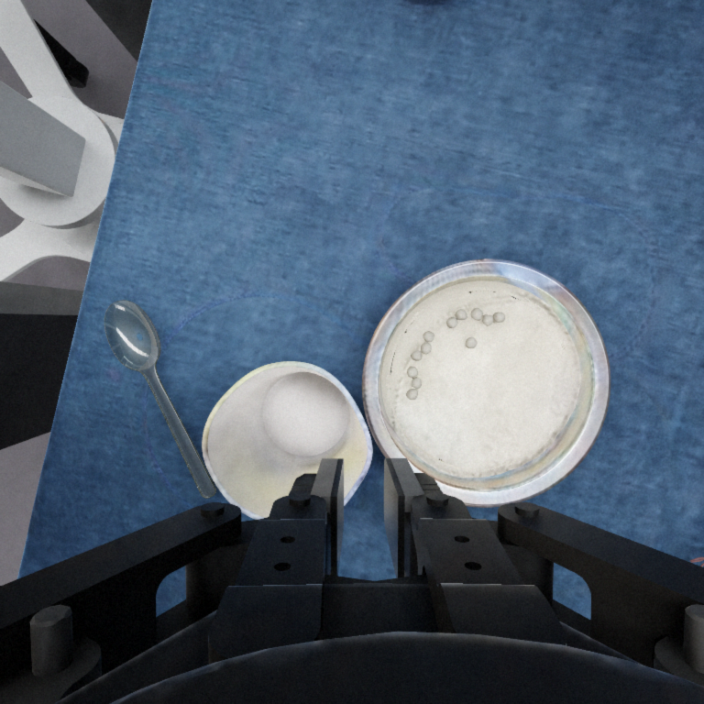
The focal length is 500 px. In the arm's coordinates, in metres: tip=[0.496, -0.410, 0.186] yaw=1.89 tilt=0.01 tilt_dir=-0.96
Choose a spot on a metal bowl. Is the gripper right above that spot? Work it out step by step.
Metal bowl: at (587, 354)
Going straight down, the gripper lands at: (360, 428)
Error right in the picture ≈ 0.125 m
Error up in the picture ≈ 0.034 m
Picture right, in the arm's axes = (cos(yaw), sin(yaw)) = (cos(1.89), sin(1.89)) = (-0.314, 0.949)
Picture up, in the arm's axes = (-sin(yaw), cos(yaw)) = (-0.949, -0.314)
Move = error right × picture right + error up × picture up = 0.125 × (-0.314, 0.949) + 0.034 × (-0.949, -0.314) = (-0.072, 0.108) m
Goal = tip + move = (0.496, -0.410) + (-0.072, 0.108) = (0.424, -0.302) m
Length of the move = √((-0.072)² + 0.108²) = 0.130 m
Lined up (within 0.02 m)? 0.130 ≥ 0.02, so no
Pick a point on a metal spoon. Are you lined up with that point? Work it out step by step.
Metal spoon: at (123, 317)
Going straight down, the gripper lands at: (360, 428)
Error right in the picture ≈ -0.146 m
Error up in the picture ≈ 0.056 m
Picture right, in the arm's axes = (cos(yaw), sin(yaw)) = (cos(1.89), sin(1.89)) = (-0.314, 0.949)
Picture up, in the arm's axes = (-sin(yaw), cos(yaw)) = (-0.949, -0.314)
Move = error right × picture right + error up × picture up = -0.146 × (-0.314, 0.949) + 0.056 × (-0.949, -0.314) = (-0.007, -0.156) m
Goal = tip + move = (0.496, -0.410) + (-0.007, -0.156) = (0.489, -0.566) m
Length of the move = √((-0.007)² + (-0.156)²) = 0.156 m
Lined up (within 0.02 m)? 0.156 ≥ 0.02, so no
